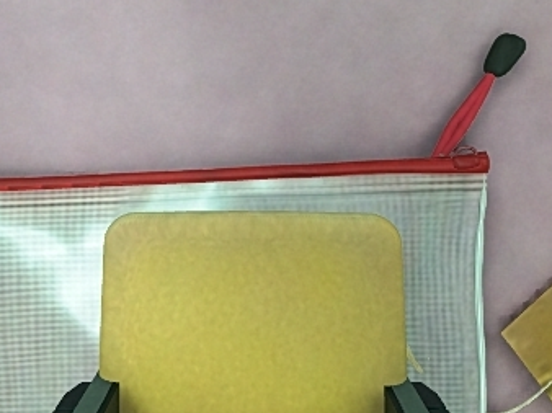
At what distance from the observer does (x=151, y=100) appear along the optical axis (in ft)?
0.686

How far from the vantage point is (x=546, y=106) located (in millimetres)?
216

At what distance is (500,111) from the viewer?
0.706 ft

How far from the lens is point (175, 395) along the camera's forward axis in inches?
4.27

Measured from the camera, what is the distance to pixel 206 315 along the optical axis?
10.9 centimetres

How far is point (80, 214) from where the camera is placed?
0.660 ft

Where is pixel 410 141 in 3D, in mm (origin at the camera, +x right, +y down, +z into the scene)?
(59, -29, 214)

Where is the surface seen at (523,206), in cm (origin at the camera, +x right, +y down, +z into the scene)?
(10.9, 0.0, 21.7)

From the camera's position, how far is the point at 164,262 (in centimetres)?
10.9

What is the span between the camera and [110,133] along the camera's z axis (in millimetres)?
209

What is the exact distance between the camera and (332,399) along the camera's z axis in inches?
4.33

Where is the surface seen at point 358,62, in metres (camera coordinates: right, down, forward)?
(0.036, -0.064, 0.212)

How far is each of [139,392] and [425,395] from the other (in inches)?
2.62

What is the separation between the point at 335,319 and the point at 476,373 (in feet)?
0.432

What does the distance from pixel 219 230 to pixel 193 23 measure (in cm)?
13.5
